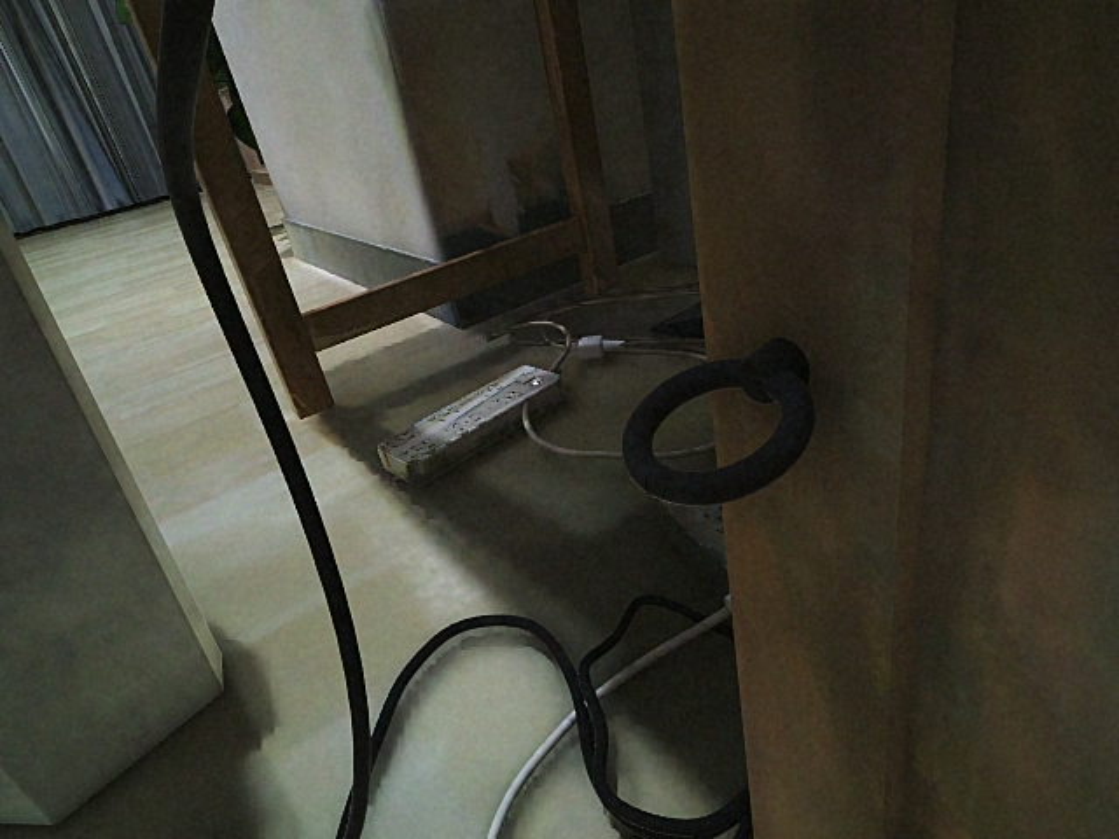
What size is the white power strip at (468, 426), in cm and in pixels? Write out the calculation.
Actual size ≈ 21.1 cm
Edges: (388, 471), (561, 376)
Size in pixels = √((561 − 388)² + (471 − 376)²) = 197 px
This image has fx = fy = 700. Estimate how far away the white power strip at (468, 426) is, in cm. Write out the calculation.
Distance from the camera = focal length × actual size / size in pixels = 700 × 21.1 / 197 = 75.0 cm
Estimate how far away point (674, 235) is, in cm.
110.5
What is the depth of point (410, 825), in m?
0.38
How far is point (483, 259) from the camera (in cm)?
95.8
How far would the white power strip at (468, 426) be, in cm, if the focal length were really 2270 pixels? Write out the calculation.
Distance from the camera = focal length × actual size / size in pixels = 2270 × 21.1 / 197 = 243.1 cm
